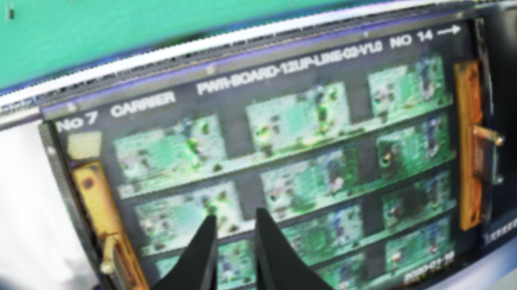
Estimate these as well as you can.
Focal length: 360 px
[request] After a 20 centimeters push forward along its pointing axis, is the end effector still shy of the surface at 152,229?
(A) No
(B) Yes
[reply] A
[request] What planar nudge makes the fingers point straight at the black board rack located at 413,36?
(A) left 12.5 centimeters, then down 2.3 centimeters
(B) right 12.5 centimeters, then down 2.3 centimeters
(C) left 12.5 centimeters, then up 2.3 centimeters
(D) right 12.5 centimeters, then up 2.3 centimeters
[reply] D
[request] how far do the fingers have to go forward to get to the black board rack located at 413,36
(A) 14.8 centimeters
(B) 7.5 centimeters
[reply] A
[request] Horizontal and vertical move so the jaws point at the surface at 152,229?
(A) right 5.5 centimeters, then up 9.0 centimeters
(B) right 5.5 centimeters, then down 9.0 centimeters
(C) left 5.5 centimeters, then down 9.0 centimeters
(D) left 5.5 centimeters, then up 9.0 centimeters
[reply] C
